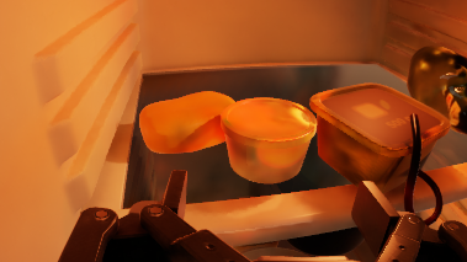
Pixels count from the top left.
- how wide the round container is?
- About 2.7in.
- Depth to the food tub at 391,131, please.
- About 9.2in.
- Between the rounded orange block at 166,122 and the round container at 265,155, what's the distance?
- About 3.8in.
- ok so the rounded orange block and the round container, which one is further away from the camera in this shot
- The rounded orange block.
